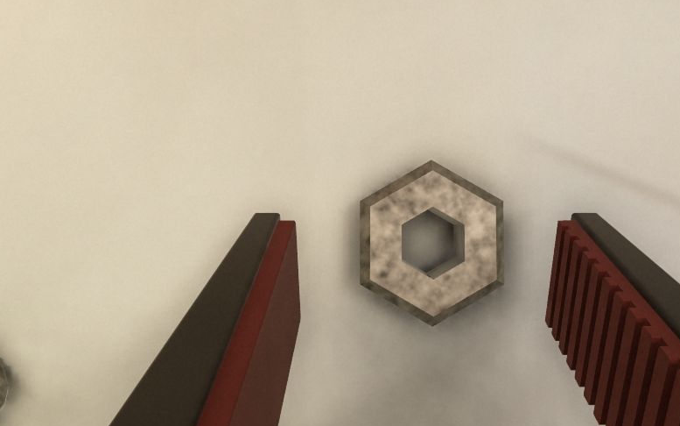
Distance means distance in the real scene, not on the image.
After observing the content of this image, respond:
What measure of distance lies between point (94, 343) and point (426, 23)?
0.357 feet

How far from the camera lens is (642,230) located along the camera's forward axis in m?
0.125

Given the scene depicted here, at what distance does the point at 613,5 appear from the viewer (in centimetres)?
12.6

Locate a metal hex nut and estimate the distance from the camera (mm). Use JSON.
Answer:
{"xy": [473, 225], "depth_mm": 112}

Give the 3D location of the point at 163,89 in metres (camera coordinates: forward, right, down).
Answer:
(0.133, -0.042, -0.030)

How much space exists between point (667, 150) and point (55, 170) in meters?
0.145

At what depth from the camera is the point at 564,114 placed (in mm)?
127

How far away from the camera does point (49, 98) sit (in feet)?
0.440

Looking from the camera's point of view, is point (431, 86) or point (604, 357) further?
point (431, 86)

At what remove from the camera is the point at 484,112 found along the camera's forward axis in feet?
0.419

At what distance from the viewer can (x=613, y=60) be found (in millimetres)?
126

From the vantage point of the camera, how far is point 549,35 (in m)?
0.127

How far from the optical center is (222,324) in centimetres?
6.7

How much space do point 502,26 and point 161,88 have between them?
83 millimetres

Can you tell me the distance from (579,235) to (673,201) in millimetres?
52

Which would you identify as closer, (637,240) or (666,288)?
(666,288)

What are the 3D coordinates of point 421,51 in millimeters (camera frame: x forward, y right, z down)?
(129, 20, -39)
